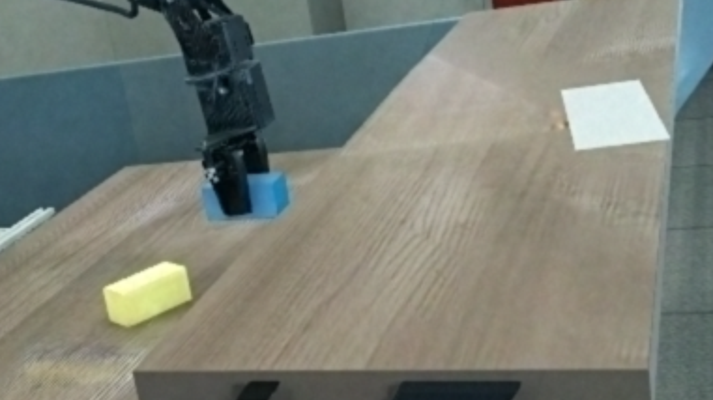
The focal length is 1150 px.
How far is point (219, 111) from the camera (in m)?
0.862
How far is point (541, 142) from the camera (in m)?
0.675
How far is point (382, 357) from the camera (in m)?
0.443
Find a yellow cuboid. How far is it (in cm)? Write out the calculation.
Location: (171, 290)
Edge pixels: (108, 310), (186, 277)
Apparent size = sqrt((186 - 108)**2 + (310 - 277)**2) = 85 px
True size ~ 6.6 cm
Depth = focal length * true size / apparent size = 1150 * 6.6 / 85 = 89.3 cm
